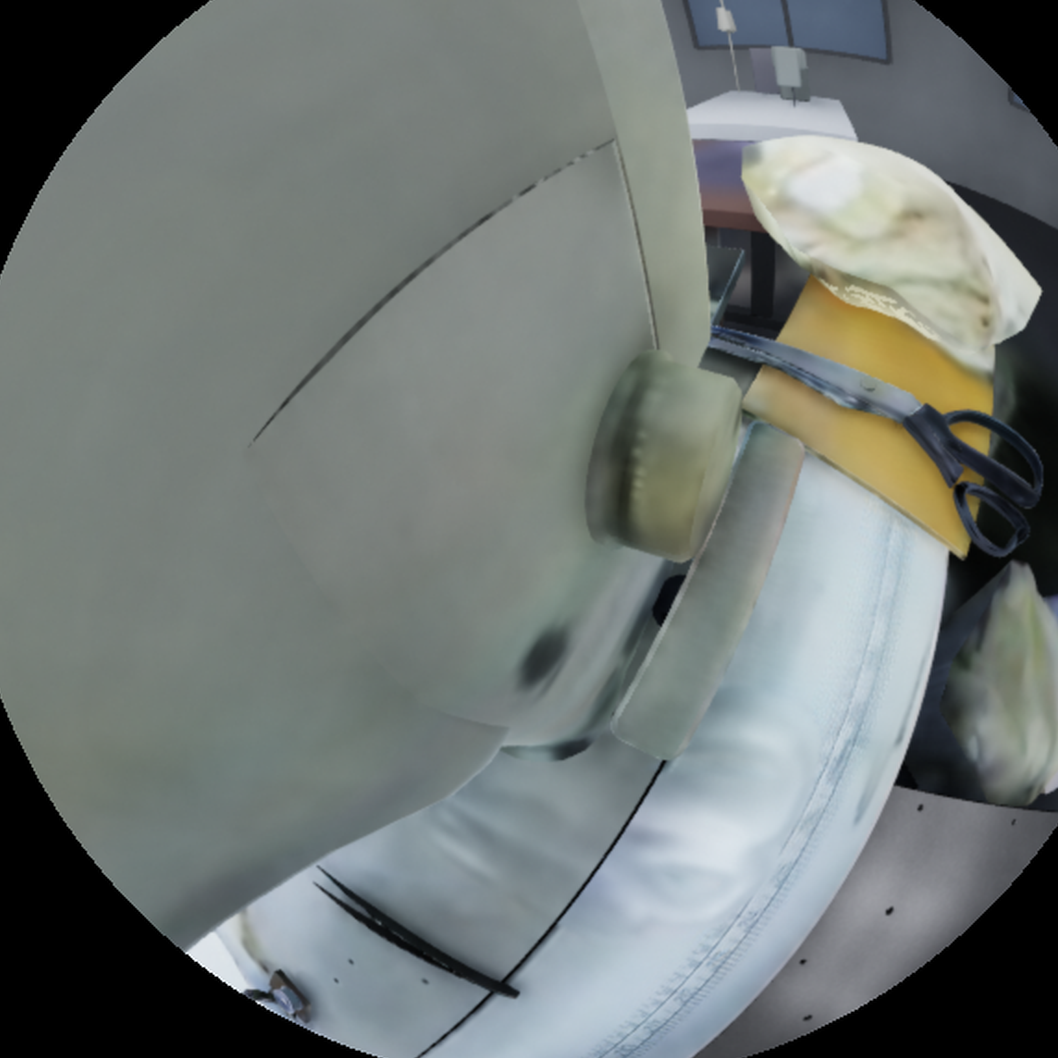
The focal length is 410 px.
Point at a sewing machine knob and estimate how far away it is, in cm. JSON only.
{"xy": [637, 467], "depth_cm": 7.8}
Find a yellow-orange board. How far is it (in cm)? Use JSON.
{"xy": [851, 454], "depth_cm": 18.6}
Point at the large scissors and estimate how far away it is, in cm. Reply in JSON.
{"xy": [816, 370], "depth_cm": 21.2}
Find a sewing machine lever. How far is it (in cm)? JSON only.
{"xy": [727, 576], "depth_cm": 11.1}
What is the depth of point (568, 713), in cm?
12.5
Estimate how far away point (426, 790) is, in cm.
6.9
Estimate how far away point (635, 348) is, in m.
0.08
